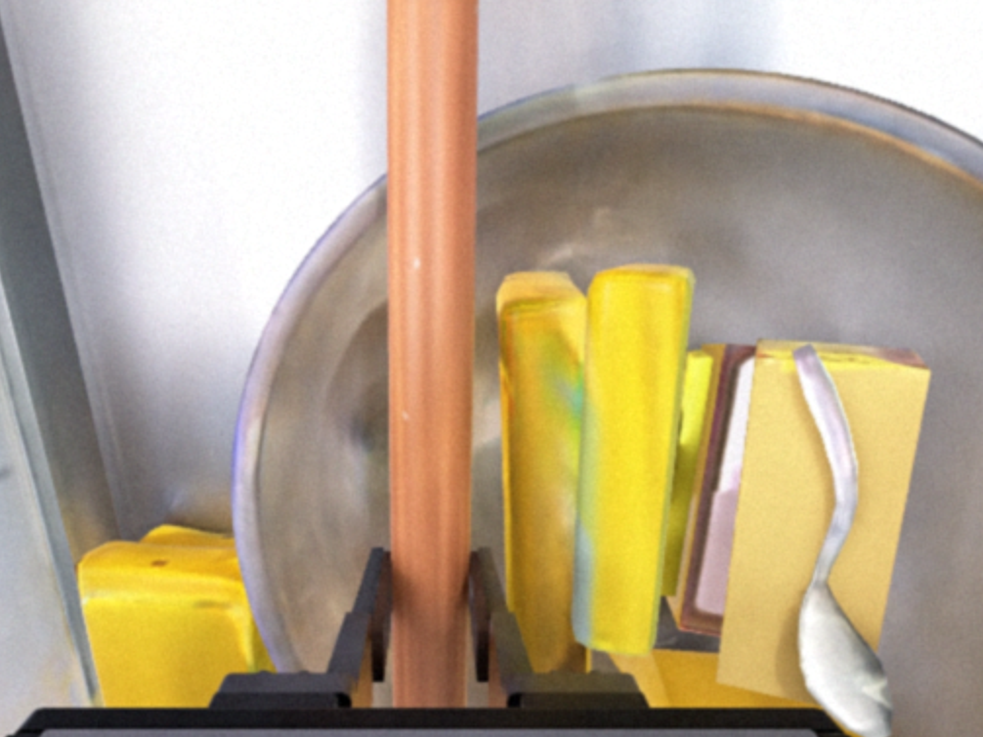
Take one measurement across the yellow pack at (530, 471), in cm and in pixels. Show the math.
Real size ~ 2.6 cm
Endpoints: (502, 472), (578, 471)
Size in the image = sqrt((578 - 502)**2 + (472 - 471)**2) = 76 px
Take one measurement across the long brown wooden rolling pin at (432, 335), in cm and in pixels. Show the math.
Real size ~ 2.3 cm
Endpoints: (389, 335), (474, 335)
Size in the image = 474 - 389 = 85 px
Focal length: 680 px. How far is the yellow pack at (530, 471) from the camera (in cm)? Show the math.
Depth = focal length * real size / size in the image = 680 * 2.6 / 76 = 23.3 cm
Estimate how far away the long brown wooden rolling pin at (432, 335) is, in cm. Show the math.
Depth = focal length * real size / size in the image = 680 * 2.3 / 85 = 18.4 cm
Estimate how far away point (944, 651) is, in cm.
26.2
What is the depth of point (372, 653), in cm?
17.1
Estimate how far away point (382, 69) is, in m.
0.30
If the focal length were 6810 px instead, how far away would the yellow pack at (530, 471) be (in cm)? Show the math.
Depth = focal length * real size / size in the image = 6810 * 2.6 / 76 = 233.0 cm
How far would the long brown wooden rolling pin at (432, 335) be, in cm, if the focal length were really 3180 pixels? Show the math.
Depth = focal length * real size / size in the image = 3180 * 2.3 / 85 = 86.0 cm
